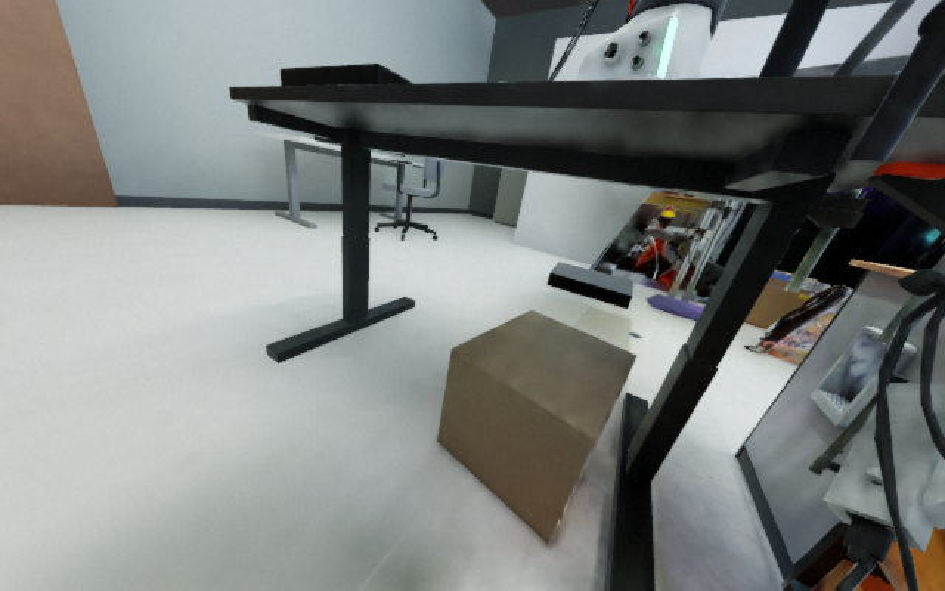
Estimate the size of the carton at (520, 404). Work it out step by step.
Physical span ~ 42.8 cm
Opposite edges: (483, 484), (559, 322)
Apparent span = sqrt((559 - 483)**2 + (484 - 322)**2) = 179 px
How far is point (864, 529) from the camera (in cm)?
18.1
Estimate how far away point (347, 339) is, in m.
1.007
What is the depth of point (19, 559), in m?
0.389
